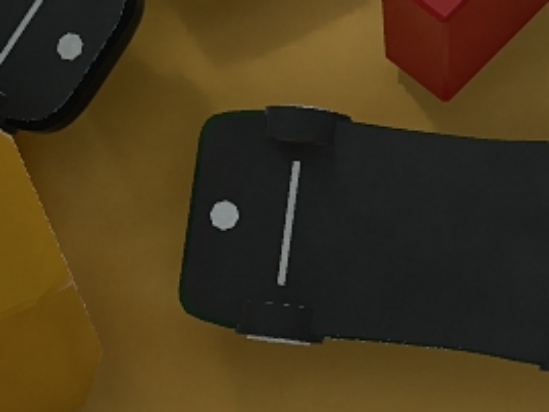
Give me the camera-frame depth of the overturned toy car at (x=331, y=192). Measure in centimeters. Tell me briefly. 27 cm, roughly.
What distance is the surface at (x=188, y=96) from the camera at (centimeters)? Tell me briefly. 30 cm, roughly.
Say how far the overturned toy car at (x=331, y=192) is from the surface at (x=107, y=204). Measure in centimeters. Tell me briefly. The distance is about 4 cm.
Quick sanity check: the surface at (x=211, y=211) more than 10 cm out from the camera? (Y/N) Y.
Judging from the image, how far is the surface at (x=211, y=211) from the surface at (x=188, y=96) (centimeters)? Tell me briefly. Roughly 3 cm.
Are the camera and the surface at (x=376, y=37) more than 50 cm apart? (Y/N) N.
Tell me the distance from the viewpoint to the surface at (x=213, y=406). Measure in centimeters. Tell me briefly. Somewhere near 28 cm.
